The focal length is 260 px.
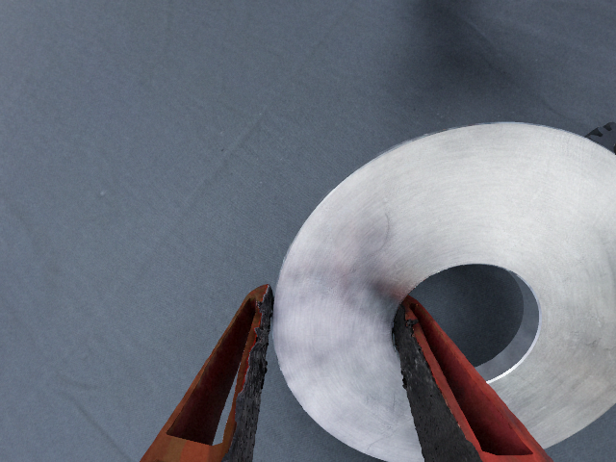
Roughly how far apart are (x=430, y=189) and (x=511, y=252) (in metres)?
0.035

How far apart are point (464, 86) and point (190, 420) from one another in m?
0.301

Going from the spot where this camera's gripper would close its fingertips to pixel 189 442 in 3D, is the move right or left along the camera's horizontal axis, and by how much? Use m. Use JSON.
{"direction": "left", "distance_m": 0.031}

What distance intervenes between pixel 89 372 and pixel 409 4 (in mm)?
444

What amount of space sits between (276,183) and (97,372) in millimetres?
203

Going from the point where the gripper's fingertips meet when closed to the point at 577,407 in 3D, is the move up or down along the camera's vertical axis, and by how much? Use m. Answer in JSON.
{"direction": "down", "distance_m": 0.039}

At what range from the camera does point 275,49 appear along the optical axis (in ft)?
0.897

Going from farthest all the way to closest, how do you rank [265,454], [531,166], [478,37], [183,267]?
[478,37] → [183,267] → [265,454] → [531,166]

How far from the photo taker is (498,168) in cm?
7.7

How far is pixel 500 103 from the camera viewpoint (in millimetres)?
230

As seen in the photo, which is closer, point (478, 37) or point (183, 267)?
point (183, 267)

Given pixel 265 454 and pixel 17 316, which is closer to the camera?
pixel 265 454

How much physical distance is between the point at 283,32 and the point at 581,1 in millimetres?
290

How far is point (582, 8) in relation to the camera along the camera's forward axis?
249 millimetres

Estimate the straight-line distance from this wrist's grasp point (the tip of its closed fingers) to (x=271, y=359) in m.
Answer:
0.113

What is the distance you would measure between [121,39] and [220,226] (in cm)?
26.8

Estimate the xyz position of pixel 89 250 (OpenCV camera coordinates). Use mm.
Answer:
(-192, 17, 230)

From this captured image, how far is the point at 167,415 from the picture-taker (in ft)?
0.614

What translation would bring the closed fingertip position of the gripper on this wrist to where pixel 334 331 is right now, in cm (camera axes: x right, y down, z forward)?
(0.0, 0.7, -1.2)

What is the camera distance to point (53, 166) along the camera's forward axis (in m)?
0.260

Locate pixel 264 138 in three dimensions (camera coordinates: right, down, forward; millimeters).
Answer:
(-41, -87, 244)

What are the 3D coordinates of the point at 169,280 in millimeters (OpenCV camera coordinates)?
(-113, 41, 215)

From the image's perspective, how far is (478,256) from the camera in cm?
8.5

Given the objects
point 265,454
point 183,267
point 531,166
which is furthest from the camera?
point 183,267

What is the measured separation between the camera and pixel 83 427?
190mm

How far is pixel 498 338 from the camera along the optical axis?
18.0 centimetres

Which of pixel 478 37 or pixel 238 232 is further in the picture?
pixel 478 37
